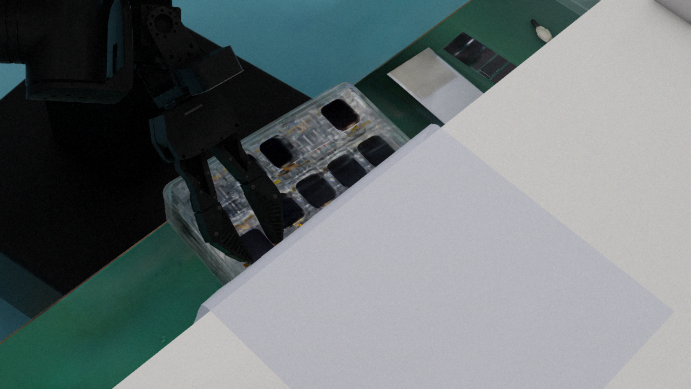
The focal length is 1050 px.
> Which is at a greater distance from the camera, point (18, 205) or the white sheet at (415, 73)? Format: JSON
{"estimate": "point (18, 205)"}
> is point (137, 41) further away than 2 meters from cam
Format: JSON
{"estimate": false}
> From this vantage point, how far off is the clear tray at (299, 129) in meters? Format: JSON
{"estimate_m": 1.31}
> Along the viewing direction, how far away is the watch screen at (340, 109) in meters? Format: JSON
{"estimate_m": 1.33}
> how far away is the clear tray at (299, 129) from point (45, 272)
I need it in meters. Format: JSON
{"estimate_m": 0.61}
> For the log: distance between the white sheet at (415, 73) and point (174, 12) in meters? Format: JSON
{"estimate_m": 0.46}
